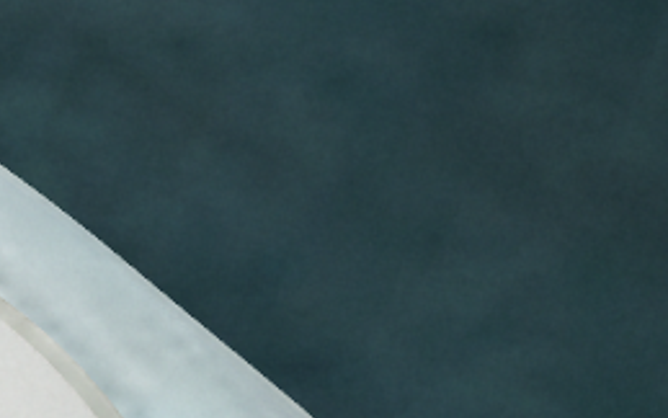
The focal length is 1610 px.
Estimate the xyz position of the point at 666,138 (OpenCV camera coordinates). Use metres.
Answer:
(0.064, -0.014, 0.317)

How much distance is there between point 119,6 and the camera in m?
0.327

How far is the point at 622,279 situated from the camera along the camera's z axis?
302mm

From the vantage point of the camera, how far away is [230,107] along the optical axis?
0.316 metres

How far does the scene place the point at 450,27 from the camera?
0.327m

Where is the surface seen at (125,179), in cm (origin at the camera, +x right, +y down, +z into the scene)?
(-4.0, -0.6, 30.8)

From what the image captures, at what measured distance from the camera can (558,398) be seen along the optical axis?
29.0 centimetres

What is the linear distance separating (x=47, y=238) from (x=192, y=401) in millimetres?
35

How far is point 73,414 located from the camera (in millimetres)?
220

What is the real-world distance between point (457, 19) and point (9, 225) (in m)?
0.121

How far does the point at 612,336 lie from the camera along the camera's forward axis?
296mm

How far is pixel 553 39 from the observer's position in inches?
12.85

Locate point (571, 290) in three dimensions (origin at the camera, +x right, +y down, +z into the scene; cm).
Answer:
(4.4, 1.5, 30.0)

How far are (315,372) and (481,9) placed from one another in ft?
0.283

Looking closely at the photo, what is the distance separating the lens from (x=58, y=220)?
0.805 feet
